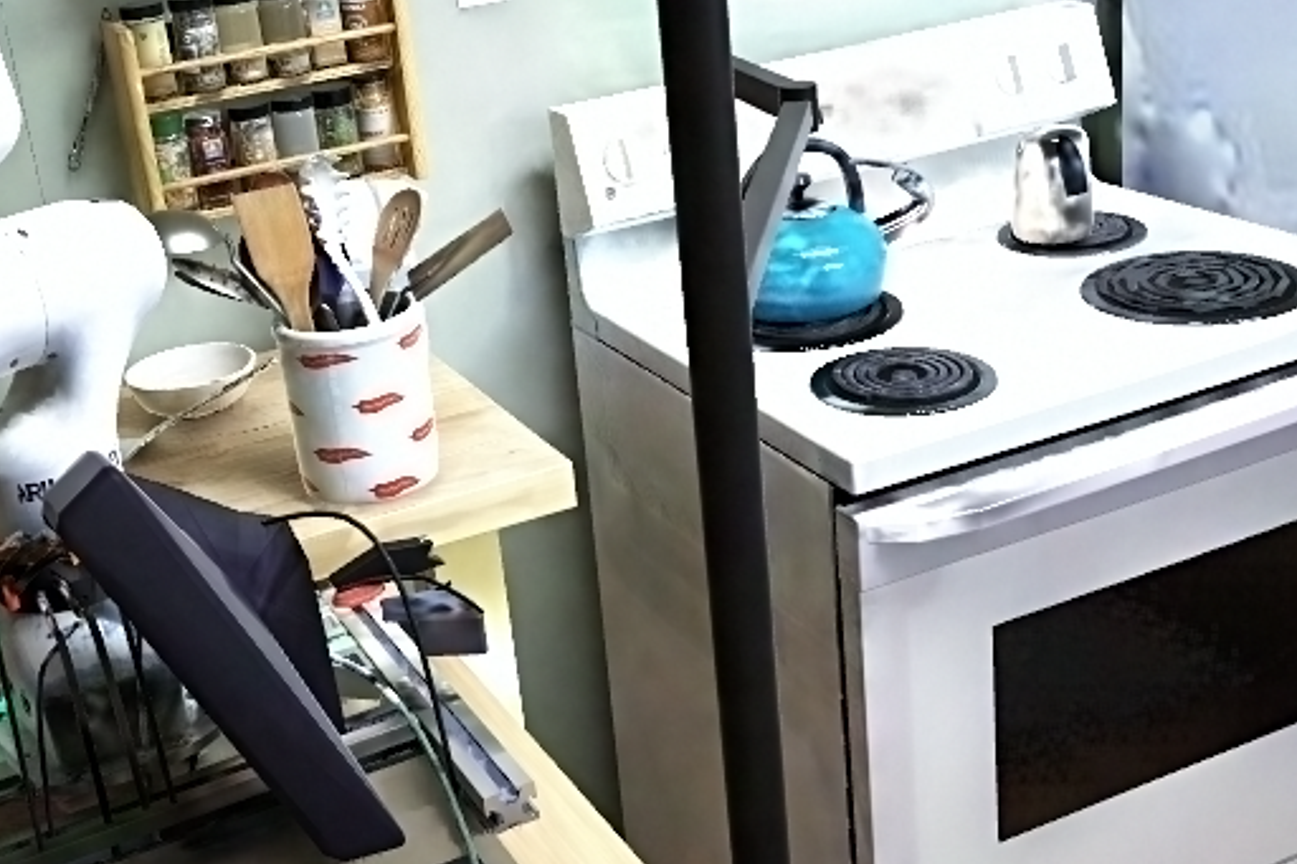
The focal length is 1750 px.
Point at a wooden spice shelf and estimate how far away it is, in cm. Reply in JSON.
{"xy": [127, 110], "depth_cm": 190.2}
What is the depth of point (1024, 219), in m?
2.141
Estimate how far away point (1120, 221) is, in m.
2.200
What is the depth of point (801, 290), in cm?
194.0
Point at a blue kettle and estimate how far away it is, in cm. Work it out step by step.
Pixel: (814, 277)
Edge pixels: (823, 318), (875, 159)
Span in pixels = √((875 − 823)² + (318 − 159)²) = 167 px
True span ≈ 19.8 cm
Distance = focal length × true span ÷ span in pixels = 1750 × 19.8 ÷ 167 = 207.5 cm
